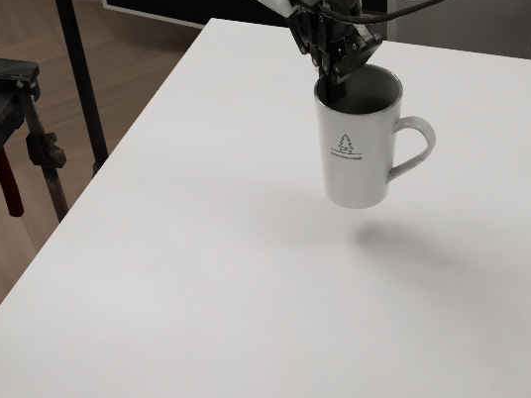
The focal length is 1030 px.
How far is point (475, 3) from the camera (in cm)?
214.7
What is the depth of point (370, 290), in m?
1.044
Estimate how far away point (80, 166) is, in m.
2.439
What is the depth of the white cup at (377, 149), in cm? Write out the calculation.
True size ≈ 13.8 cm
Edge pixels: (369, 64), (382, 200)
Size in pixels = √((382 - 369)² + (200 - 64)²) = 137 px
Depth = focal length × true size / size in pixels = 1030 × 13.8 / 137 = 103.8 cm
